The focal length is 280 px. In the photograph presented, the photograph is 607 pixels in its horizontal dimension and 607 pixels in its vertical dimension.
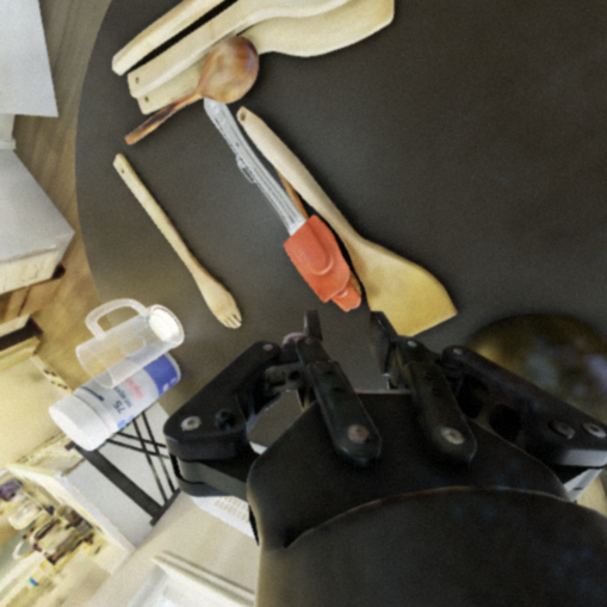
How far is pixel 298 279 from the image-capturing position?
38.5cm

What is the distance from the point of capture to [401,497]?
0.136 ft

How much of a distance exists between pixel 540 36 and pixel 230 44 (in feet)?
0.810

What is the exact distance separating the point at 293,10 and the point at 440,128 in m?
0.153

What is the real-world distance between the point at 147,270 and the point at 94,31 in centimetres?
136.1

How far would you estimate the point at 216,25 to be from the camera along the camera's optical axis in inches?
11.65

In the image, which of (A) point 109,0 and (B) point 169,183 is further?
(A) point 109,0

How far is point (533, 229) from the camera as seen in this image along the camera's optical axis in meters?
0.262

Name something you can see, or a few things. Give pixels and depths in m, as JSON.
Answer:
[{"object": "clear mug", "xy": [135, 352], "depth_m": 0.459}, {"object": "red kitchen utensil", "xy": [316, 253], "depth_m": 0.322}, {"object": "wooden utensil", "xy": [389, 286], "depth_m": 0.328}, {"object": "wooden spatula", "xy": [333, 22], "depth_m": 0.264}]

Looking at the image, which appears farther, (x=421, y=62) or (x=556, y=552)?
(x=421, y=62)

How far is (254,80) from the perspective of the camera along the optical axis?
0.304m

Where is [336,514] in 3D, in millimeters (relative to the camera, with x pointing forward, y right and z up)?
(58, 7, -49)

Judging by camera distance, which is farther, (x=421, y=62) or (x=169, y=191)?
(x=169, y=191)

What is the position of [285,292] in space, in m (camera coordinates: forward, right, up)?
(0.403, -0.029, 0.005)

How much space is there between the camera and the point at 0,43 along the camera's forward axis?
122.6 cm

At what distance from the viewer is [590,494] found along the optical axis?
0.195 meters

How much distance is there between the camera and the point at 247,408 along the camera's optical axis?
10.3 cm

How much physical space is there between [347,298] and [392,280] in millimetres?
54
